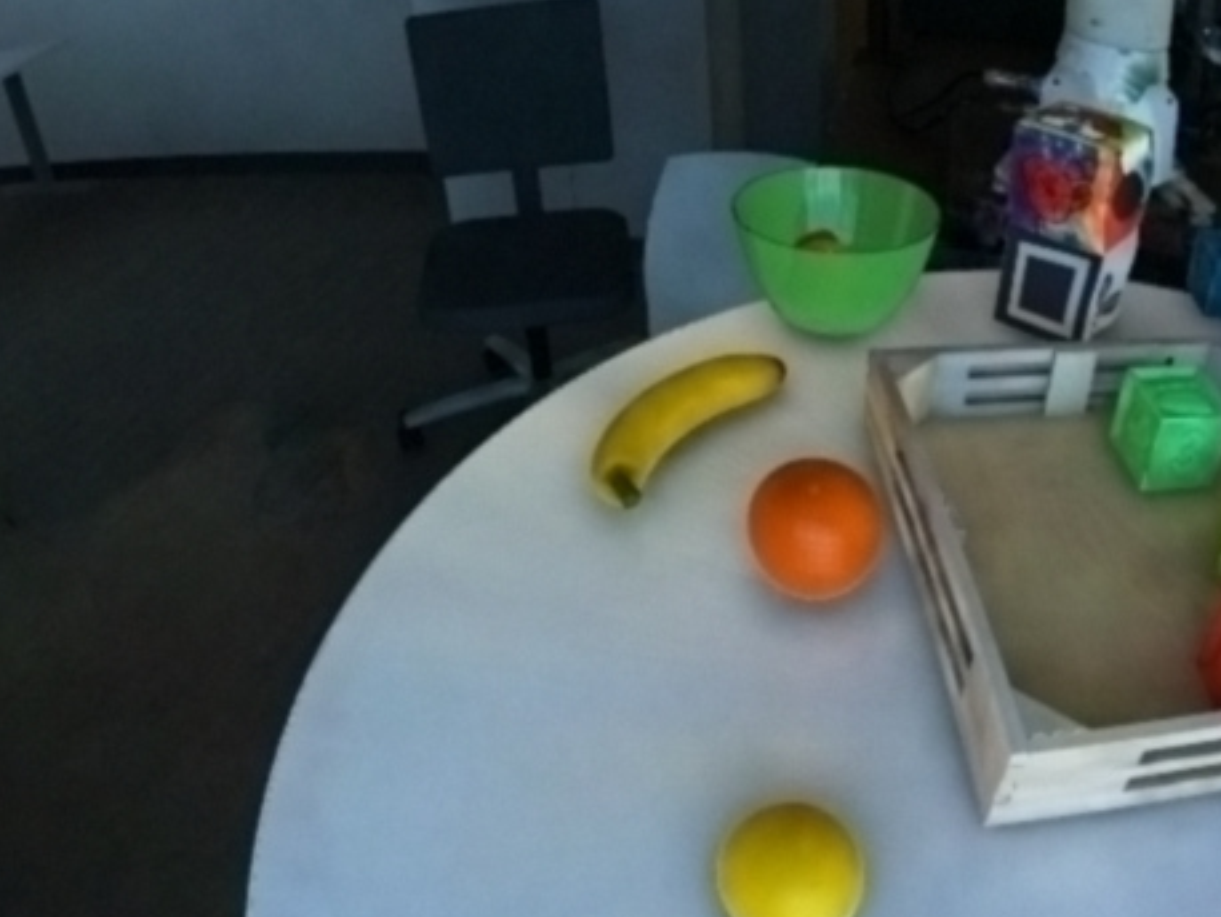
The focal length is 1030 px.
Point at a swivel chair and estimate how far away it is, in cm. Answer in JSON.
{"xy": [529, 94], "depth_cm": 214.3}
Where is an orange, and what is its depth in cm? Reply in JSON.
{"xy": [825, 531], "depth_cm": 47.4}
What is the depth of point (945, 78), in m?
1.233
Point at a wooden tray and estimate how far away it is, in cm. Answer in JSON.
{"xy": [1091, 593], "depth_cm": 48.0}
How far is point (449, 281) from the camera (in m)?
2.111
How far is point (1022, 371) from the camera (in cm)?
58.8
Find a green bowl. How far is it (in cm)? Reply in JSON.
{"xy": [769, 230], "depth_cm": 75.2}
